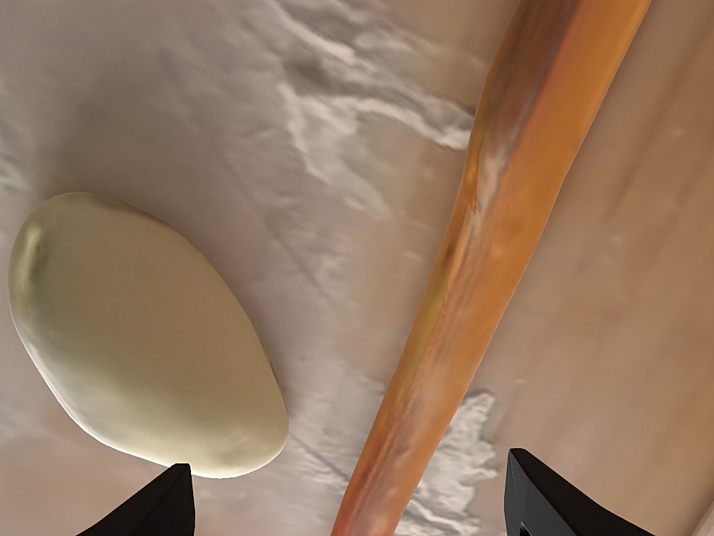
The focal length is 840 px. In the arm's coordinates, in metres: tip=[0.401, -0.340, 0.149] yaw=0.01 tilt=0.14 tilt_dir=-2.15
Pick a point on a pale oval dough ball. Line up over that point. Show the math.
Pale oval dough ball: at (183, 387)
Going straight down, the gripper lands at: (380, 222)
Offset right in the picture ≈ -0.054 m
Offset up in the picture ≈ -0.037 m
Picture right, in the arm's axes = (cos(yaw), sin(yaw)) = (cos(0.01), sin(0.01)) = (1.000, 0.010)
Picture up, in the arm's axes = (-sin(yaw), cos(yaw)) = (-0.010, 1.000)
Move = offset right * picture right + offset up * picture up = -0.054 * (1.000, 0.010) + (-0.037) * (-0.010, 1.000) = (-0.054, -0.038) m
New position = tip + move = (0.401, -0.340) + (-0.054, -0.038) = (0.347, -0.378) m
Length of the move = sqrt((-0.054)^2 + (-0.038)^2) = 0.066 m
Lined up already (within 0.02 m)? 0.066 >= 0.02, so no
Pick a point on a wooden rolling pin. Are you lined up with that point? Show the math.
Wooden rolling pin: at (545, 61)
Going straight down, the gripper lands at: (380, 222)
Offset right in the picture ≈ 0.039 m
Offset up in the picture ≈ 0.057 m
Picture right, in the arm's axes = (cos(yaw), sin(yaw)) = (cos(0.01), sin(0.01)) = (1.000, 0.010)
Picture up, in the arm's axes = (-sin(yaw), cos(yaw)) = (-0.010, 1.000)
Move = offset right * picture right + offset up * picture up = 0.039 * (1.000, 0.010) + 0.057 * (-0.010, 1.000) = (0.038, 0.057) m
New position = tip + move = (0.401, -0.340) + (0.038, 0.057) = (0.439, -0.283) m
Length of the move = sqrt(0.038^2 + 0.057^2) = 0.069 m
Lined up (within 0.02 m)? 0.069 >= 0.02, so no
